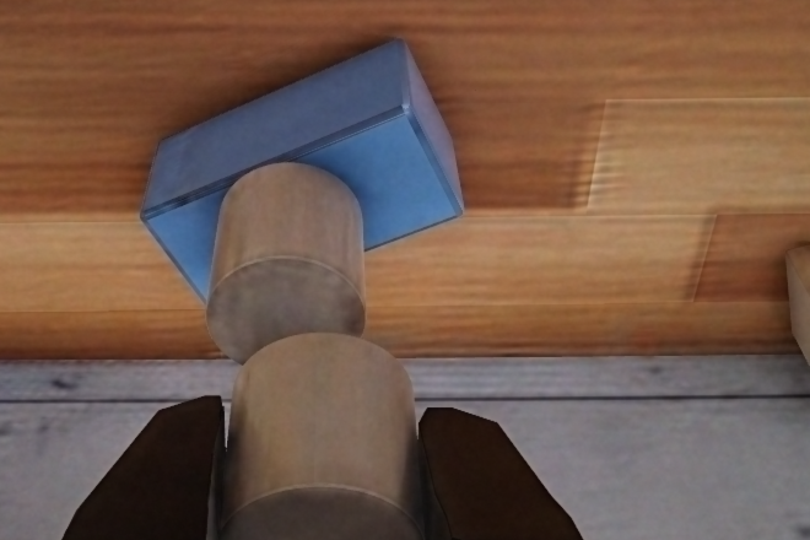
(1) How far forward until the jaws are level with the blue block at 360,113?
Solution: About 5.4 centimetres
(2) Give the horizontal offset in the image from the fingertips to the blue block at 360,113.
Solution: Right 0.7 centimetres
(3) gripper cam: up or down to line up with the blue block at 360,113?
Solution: Up
